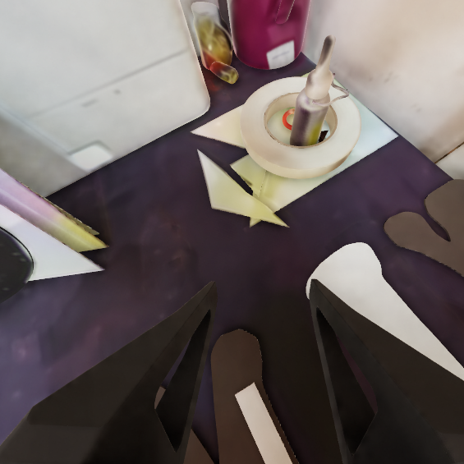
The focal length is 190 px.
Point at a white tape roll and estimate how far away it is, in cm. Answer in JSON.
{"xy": [269, 156], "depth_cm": 20.5}
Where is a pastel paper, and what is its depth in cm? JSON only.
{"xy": [250, 176], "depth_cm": 21.8}
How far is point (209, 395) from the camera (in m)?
0.158
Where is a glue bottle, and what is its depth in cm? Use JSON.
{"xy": [302, 133], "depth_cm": 19.6}
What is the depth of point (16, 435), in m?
0.036
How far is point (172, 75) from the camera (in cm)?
19.6
